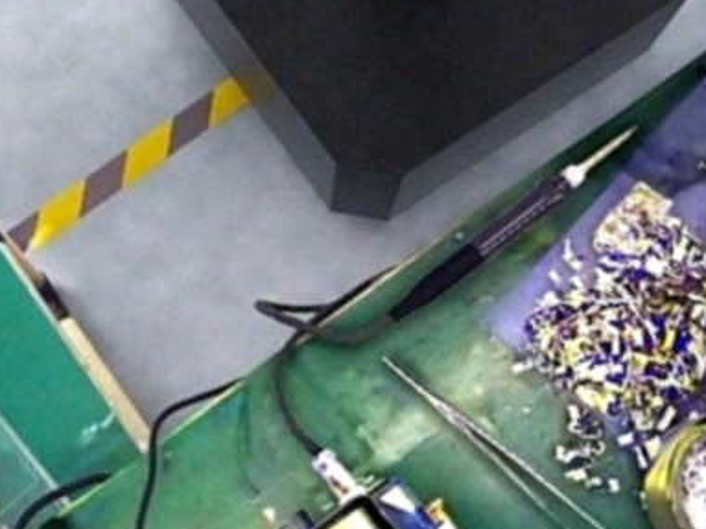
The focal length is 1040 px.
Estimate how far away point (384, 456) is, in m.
0.677
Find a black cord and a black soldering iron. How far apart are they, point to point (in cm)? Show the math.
Black cord: at (386, 319), depth ≈ 68.8 cm
Black soldering iron: at (485, 246), depth ≈ 69.0 cm
Offset across the image ≈ 8.2 cm
Depth offset = 69.0 - 68.8 = 0.2 cm
Straight-line distance = √(offset across the image² + depth offset²) = √(8.2² + 0.2²) = 8.2 cm
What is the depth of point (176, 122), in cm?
165.4
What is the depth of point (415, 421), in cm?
68.2
